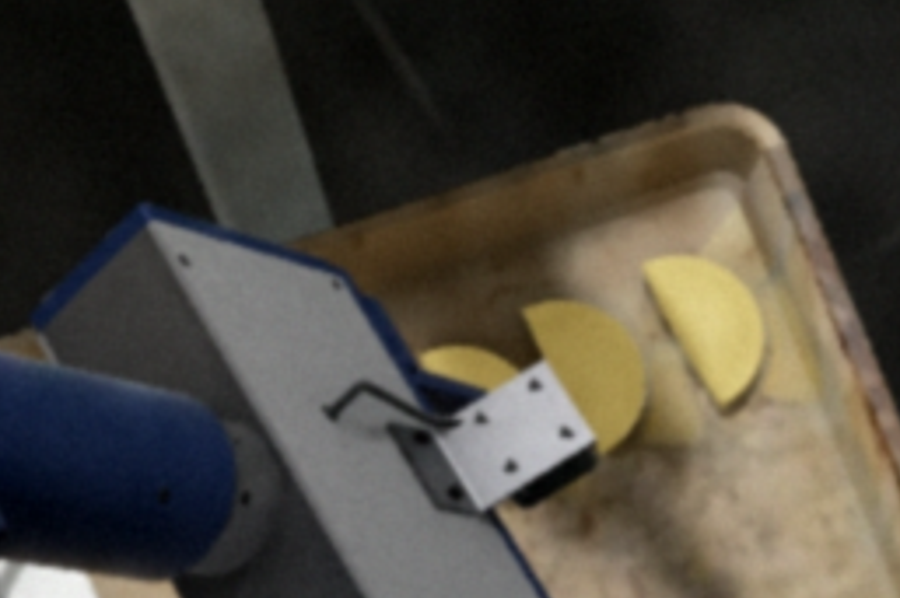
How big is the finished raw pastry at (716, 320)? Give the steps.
Physical size ~ 5.1 cm
Opposite edges: (680, 255), (749, 380)
Size in pixels = sqrt((749 - 680)**2 + (380 - 255)**2) = 143 px
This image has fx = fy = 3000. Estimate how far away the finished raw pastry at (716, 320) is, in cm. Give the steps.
Depth = focal length * physical size / size in pixels = 3000 * 5.1 / 143 = 107.0 cm
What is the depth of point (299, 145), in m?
1.15
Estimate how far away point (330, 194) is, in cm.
152.5
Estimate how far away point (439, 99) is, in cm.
154.6
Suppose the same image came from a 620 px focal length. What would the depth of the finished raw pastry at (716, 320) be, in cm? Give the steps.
Depth = focal length * physical size / size in pixels = 620 * 5.1 / 143 = 22.1 cm
